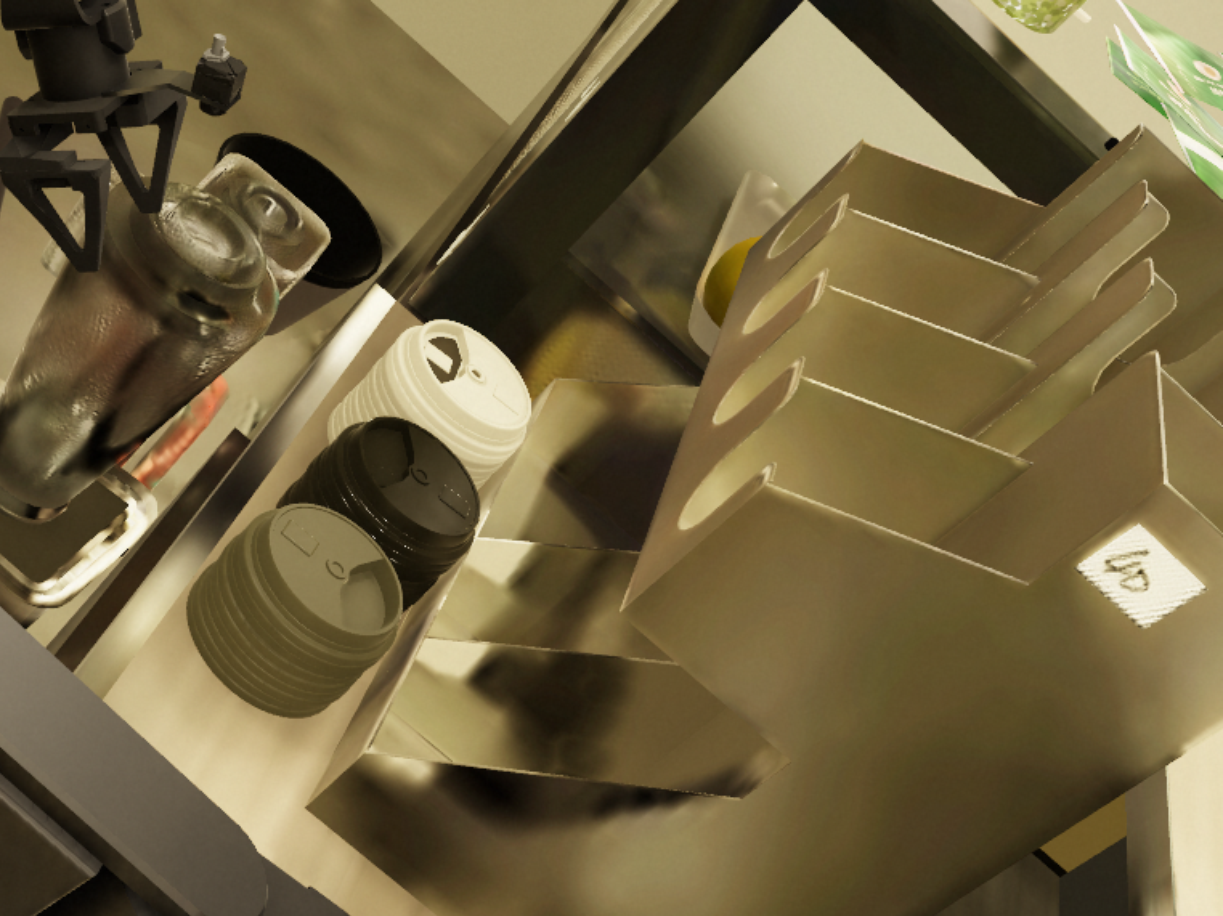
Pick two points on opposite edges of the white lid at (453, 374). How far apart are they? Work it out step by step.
Physical span ≈ 9.2 cm
Endpoints: (407, 328), (521, 442)
Span in the image = √((521 - 407)² + (442 - 328)²) = 161 px
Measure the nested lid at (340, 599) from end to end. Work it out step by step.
Physical span ≈ 9.3 cm
Endpoints: (256, 515), (389, 648)
Span in the image = √((389 - 256)² + (648 - 515)²) = 188 px
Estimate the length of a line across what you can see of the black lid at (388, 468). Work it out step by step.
Physical span ≈ 9.2 cm
Endpoints: (346, 426), (468, 548)
Span in the image = √((468 - 346)² + (548 - 426)²) = 173 px
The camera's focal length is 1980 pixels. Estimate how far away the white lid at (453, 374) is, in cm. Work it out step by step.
Depth = focal length · physical span / span in the image = 1980 · 9.2 / 161 = 113.1 cm
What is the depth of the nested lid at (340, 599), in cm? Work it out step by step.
Depth = focal length · physical span / span in the image = 1980 · 9.3 / 188 = 97.9 cm
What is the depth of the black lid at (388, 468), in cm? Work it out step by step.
Depth = focal length · physical span / span in the image = 1980 · 9.2 / 173 = 105.3 cm
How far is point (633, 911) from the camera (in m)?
0.935
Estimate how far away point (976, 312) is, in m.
1.047
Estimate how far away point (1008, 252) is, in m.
1.109
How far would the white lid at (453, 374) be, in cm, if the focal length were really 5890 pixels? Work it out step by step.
Depth = focal length · physical span / span in the image = 5890 · 9.2 / 161 = 336.6 cm
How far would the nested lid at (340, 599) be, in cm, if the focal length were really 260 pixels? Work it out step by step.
Depth = focal length · physical span / span in the image = 260 · 9.3 / 188 = 12.9 cm
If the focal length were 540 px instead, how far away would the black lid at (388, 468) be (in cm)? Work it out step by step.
Depth = focal length · physical span / span in the image = 540 · 9.2 / 173 = 28.7 cm
